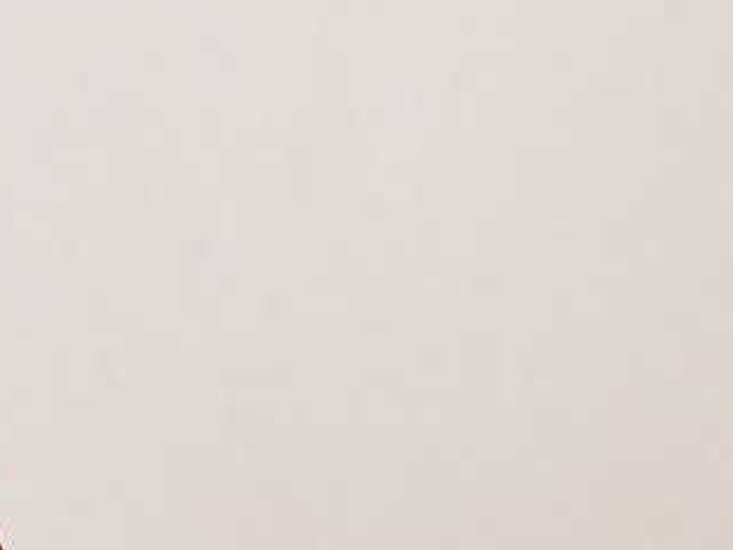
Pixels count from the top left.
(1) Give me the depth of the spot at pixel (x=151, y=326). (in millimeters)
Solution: 396
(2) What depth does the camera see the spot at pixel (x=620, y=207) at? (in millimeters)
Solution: 396
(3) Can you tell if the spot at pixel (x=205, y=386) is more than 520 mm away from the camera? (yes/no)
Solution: No
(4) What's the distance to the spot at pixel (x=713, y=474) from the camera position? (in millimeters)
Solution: 409
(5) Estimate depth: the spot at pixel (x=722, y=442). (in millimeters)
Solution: 407
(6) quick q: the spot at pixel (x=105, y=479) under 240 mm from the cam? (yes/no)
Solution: No
